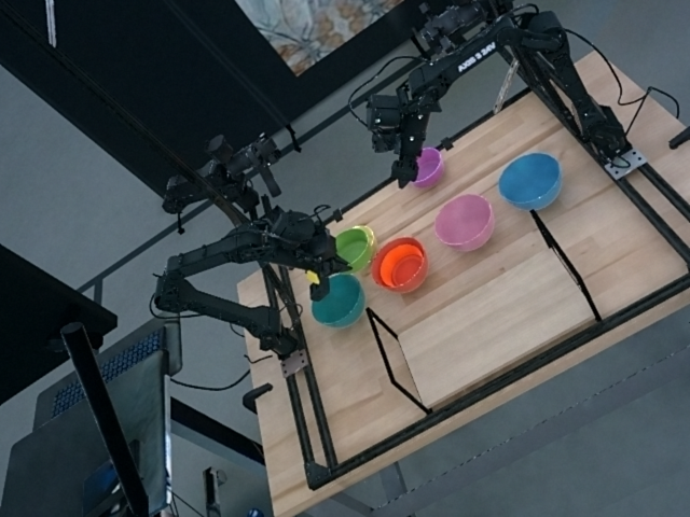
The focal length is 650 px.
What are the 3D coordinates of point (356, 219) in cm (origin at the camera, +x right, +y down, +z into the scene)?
(3.2, -11.3, 186.3)

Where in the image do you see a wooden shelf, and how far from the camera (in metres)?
(482, 319), 1.405 metres

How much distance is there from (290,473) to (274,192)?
85.9 centimetres

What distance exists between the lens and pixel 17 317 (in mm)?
1494

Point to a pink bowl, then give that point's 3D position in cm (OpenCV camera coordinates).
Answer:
[463,221], at (29.5, -9.3, 162.6)

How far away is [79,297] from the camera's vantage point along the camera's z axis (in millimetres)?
1523

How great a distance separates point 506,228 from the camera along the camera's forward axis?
5.119 feet

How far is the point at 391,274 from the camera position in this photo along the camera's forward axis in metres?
1.657

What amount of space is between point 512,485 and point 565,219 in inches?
39.91

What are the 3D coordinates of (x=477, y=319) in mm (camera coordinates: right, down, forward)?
(287, 132, 1413)

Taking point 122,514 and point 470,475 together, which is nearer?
point 122,514

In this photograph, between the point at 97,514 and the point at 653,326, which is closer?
the point at 97,514

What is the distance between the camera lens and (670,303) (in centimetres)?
125.5

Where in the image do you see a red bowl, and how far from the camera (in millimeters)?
[410, 284], 1549 millimeters

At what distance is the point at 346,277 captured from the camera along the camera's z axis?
1.673 meters

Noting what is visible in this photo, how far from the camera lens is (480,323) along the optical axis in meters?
1.402

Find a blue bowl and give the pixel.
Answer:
(526, 179)

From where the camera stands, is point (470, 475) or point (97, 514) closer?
point (97, 514)

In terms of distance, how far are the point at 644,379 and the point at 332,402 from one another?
742 millimetres

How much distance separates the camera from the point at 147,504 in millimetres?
1484

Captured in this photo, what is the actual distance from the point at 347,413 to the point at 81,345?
60.7 cm
